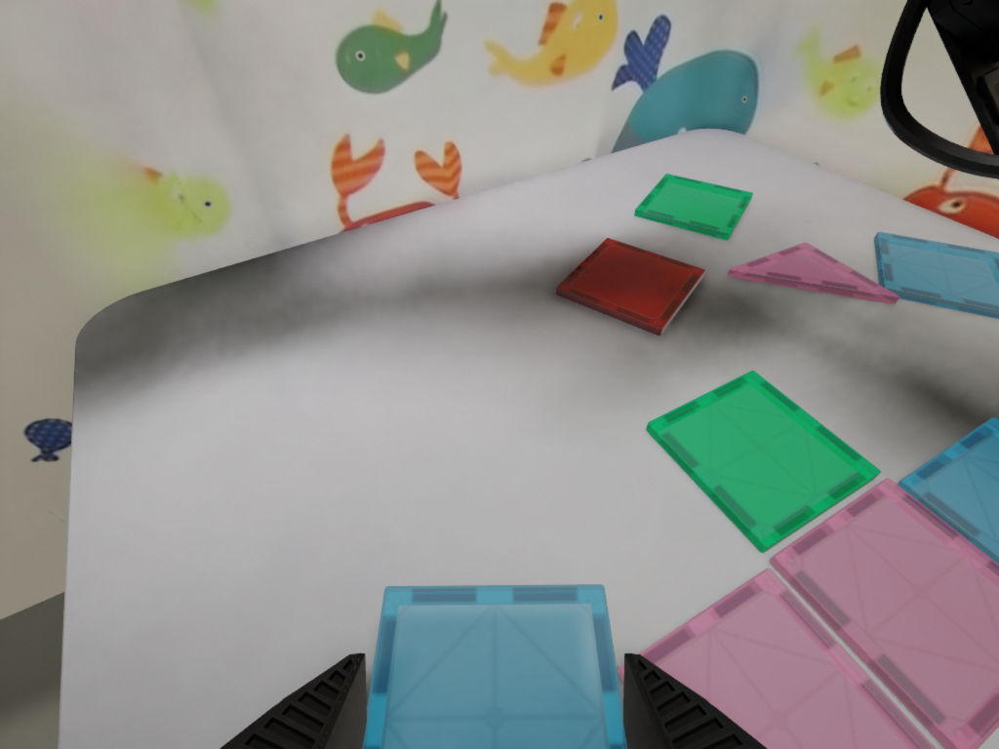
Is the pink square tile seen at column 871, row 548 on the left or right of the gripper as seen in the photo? right
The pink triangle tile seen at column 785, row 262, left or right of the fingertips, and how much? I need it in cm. right: 20 cm
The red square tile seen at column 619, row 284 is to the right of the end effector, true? yep
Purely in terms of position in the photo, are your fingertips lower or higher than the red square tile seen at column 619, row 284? lower
